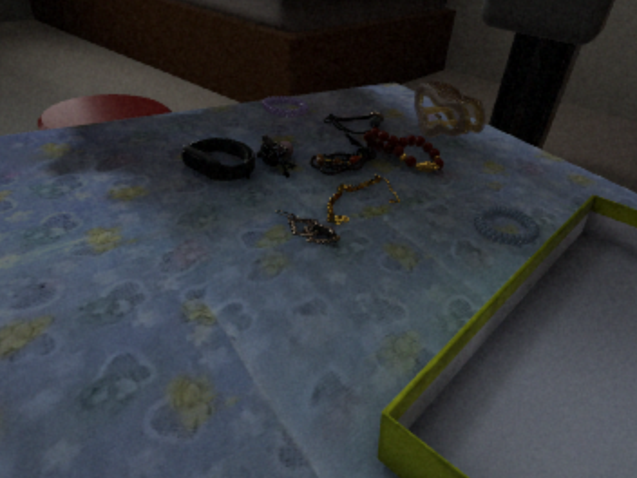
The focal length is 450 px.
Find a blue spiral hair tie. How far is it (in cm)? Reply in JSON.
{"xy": [520, 239], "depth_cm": 35.6}
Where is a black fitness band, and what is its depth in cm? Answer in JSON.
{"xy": [199, 163], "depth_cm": 38.7}
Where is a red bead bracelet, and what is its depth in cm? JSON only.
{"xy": [397, 145], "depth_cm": 44.9}
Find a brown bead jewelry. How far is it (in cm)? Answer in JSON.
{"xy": [337, 163], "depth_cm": 41.8}
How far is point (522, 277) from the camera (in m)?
0.279
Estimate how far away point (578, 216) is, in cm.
33.7
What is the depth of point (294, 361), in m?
0.248
